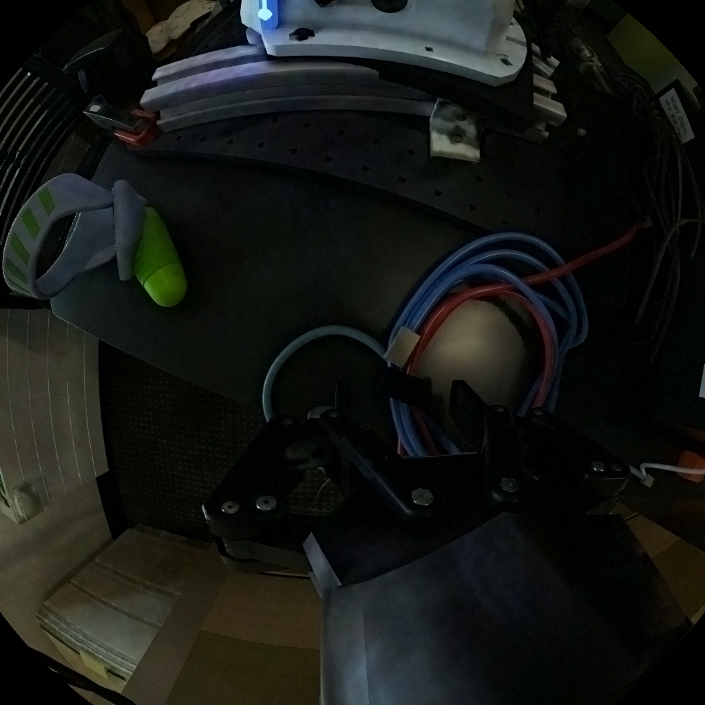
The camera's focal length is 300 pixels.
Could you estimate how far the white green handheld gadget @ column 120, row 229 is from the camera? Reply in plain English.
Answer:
Roughly 12.7 centimetres from the viewpoint.
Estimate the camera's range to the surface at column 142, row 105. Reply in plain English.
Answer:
About 12.5 centimetres from the camera.
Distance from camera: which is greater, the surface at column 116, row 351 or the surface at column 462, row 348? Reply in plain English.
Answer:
Probably the surface at column 116, row 351.
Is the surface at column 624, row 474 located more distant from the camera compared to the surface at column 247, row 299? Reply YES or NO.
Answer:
NO
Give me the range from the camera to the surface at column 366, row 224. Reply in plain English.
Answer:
18.7 centimetres or so.
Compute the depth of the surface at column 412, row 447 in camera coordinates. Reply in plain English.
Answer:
17.1 centimetres, roughly.
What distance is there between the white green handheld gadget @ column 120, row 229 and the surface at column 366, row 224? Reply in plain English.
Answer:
The distance is about 15.5 centimetres.
